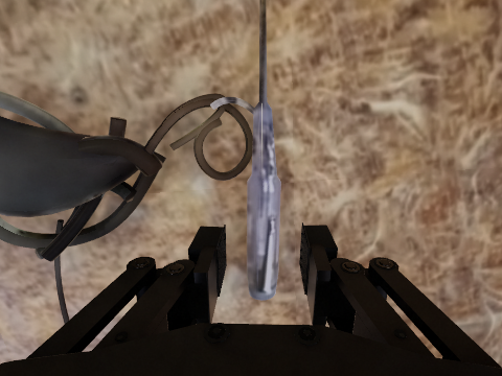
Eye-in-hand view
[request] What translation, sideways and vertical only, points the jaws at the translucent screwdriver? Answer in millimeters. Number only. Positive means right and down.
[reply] (+0, +25)
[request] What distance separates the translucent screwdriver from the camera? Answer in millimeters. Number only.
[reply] 134
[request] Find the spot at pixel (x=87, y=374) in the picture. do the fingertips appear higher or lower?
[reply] higher
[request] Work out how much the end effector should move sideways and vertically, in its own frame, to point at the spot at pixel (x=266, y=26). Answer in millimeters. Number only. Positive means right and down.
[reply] (+1, -75)
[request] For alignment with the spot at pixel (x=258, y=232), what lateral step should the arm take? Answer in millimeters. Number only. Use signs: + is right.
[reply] -2
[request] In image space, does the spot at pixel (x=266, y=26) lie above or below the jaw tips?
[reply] above
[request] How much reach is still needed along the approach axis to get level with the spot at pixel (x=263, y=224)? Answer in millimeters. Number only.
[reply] 13
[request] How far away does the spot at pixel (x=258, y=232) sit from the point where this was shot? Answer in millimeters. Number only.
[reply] 127
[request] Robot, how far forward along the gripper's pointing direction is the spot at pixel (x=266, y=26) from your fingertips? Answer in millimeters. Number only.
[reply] 24
